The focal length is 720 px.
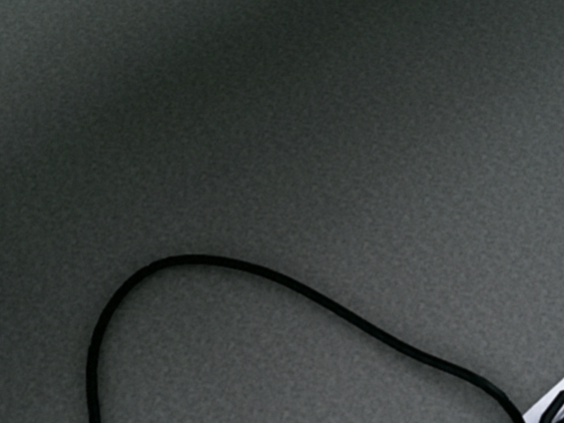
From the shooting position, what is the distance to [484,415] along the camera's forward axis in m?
0.25

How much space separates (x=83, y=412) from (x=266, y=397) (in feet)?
0.21

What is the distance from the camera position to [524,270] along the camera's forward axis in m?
0.27

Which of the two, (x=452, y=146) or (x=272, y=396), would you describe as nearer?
(x=272, y=396)

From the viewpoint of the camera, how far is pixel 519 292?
26.7 centimetres

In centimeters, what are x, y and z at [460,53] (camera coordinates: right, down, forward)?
(8.0, -7.0, 31.9)

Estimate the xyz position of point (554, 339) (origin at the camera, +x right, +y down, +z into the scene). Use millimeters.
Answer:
(99, 47, 258)

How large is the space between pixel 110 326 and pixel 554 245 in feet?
0.56

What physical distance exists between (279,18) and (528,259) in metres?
0.15

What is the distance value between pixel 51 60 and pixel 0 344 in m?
0.13

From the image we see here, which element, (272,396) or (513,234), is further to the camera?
(513,234)

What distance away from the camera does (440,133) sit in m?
0.30

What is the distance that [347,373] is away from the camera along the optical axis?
255mm

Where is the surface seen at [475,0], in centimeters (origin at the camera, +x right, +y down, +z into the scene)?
(9.0, -9.8, 33.2)

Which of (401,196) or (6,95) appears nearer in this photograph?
(401,196)

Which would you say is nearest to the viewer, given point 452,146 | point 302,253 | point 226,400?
point 226,400

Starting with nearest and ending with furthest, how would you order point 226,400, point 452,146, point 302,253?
point 226,400
point 302,253
point 452,146

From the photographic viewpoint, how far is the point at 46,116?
1.012 feet

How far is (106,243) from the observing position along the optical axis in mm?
281

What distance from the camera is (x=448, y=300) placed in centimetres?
26.6

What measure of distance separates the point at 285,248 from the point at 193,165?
5.4 cm

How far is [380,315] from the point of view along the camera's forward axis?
264mm

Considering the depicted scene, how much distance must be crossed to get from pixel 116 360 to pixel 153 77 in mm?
126
